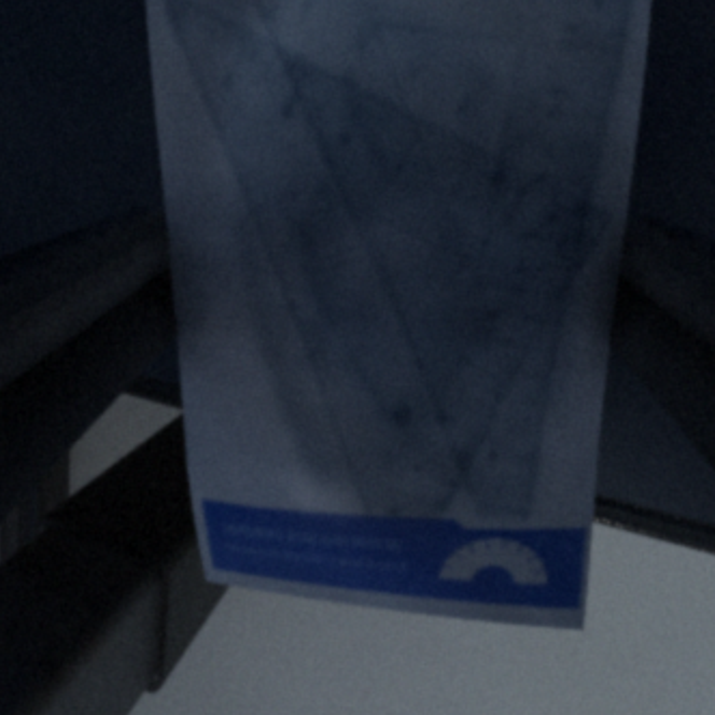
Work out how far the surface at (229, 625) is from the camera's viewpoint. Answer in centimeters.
Depth: 172.6 centimeters.
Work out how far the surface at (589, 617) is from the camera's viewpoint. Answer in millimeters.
Roughly 1401 millimeters from the viewpoint.
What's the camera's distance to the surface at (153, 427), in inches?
The camera is 62.2 inches from the surface at (153, 427).
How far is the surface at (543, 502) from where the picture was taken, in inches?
Somewhere near 4.2 inches.
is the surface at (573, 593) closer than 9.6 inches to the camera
Yes.
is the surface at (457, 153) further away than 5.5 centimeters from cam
Yes.
